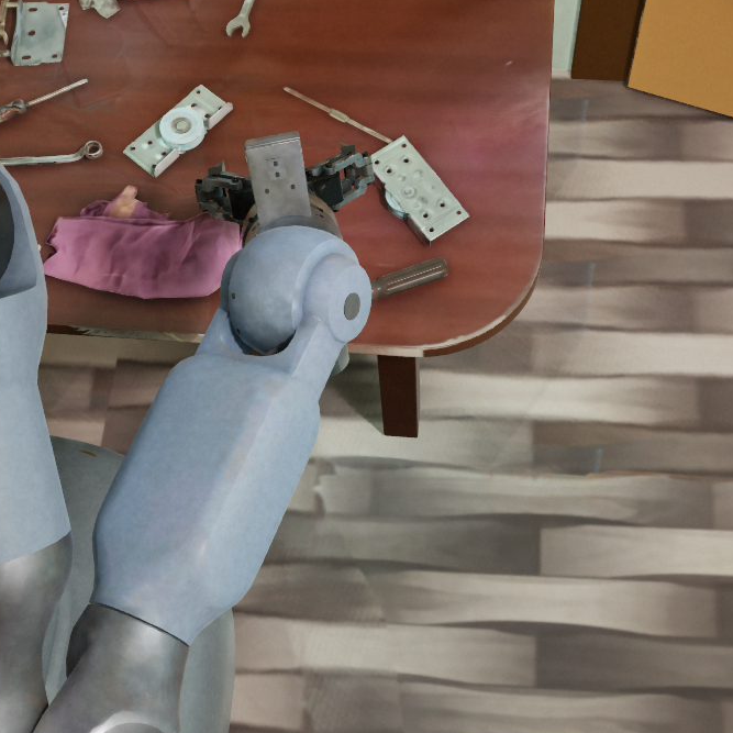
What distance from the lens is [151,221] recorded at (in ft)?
4.327

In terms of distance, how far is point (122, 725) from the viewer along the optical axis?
2.508 feet

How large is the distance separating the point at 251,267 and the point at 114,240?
0.459 m

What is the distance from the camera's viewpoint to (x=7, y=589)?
0.744 meters

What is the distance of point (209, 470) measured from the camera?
83.4 centimetres

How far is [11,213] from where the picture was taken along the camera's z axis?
0.759 metres

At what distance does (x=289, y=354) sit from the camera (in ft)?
2.871

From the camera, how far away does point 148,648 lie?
2.647 ft

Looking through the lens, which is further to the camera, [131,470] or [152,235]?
[152,235]

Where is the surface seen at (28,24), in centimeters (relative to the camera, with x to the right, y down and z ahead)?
(-37.0, -37.3, 144.7)

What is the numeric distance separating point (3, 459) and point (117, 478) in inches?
5.35

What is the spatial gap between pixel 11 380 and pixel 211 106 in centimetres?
70.4

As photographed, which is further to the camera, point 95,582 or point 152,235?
point 152,235

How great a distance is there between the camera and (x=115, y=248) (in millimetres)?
1308

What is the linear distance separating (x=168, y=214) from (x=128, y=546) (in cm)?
56.8

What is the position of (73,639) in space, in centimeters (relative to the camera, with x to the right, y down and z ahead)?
(-18.1, 16.8, 82.2)

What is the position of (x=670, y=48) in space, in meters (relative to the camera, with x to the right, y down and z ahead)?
(0.414, -0.432, 1.821)

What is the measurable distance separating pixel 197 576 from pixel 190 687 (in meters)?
0.578

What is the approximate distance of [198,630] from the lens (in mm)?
841

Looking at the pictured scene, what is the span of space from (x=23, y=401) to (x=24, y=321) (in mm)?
45
